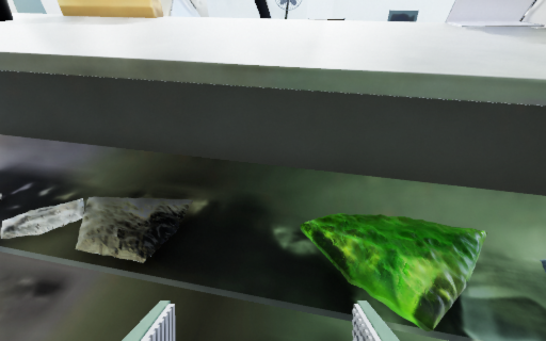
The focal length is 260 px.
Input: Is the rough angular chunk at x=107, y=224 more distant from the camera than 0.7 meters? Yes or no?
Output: no
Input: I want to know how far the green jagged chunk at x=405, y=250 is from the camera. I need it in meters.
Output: 0.319 meters
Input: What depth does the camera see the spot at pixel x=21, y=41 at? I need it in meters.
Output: 0.286 meters
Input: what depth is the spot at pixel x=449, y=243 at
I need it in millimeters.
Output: 338 millimeters
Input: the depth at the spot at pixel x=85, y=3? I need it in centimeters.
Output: 50.5 centimeters
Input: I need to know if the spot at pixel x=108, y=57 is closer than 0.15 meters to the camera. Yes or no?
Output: no
